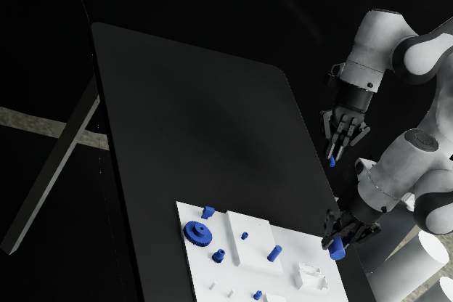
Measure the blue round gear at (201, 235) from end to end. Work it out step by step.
Real size ≈ 6.1 cm
Edges: (185, 225), (210, 242)
Size in the image = √((210 − 185)² + (242 − 225)²) = 30 px
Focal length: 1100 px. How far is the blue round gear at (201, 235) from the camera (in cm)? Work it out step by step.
Depth = focal length × real size ÷ size in the image = 1100 × 6.1 ÷ 30 = 223.7 cm
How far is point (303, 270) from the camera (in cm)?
232.5
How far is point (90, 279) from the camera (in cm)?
308.9
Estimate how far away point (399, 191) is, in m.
2.213
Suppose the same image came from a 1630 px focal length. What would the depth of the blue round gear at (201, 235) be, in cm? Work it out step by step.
Depth = focal length × real size ÷ size in the image = 1630 × 6.1 ÷ 30 = 331.4 cm
